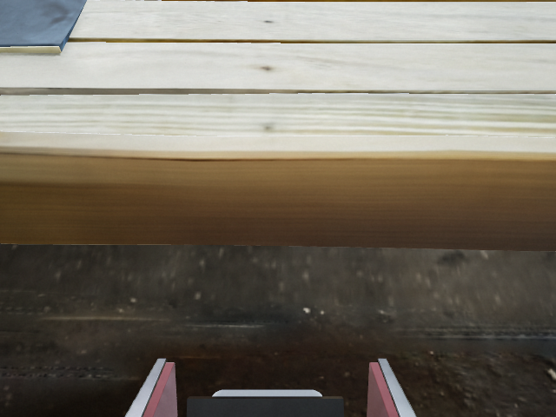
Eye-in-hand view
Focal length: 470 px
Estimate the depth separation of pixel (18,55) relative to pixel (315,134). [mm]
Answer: Approx. 59 mm.
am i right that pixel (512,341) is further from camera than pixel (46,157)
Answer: Yes.
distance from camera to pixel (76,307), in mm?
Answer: Approx. 686 mm.
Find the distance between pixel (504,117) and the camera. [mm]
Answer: Approx. 365 mm.
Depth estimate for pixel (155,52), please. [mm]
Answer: Approx. 417 mm.
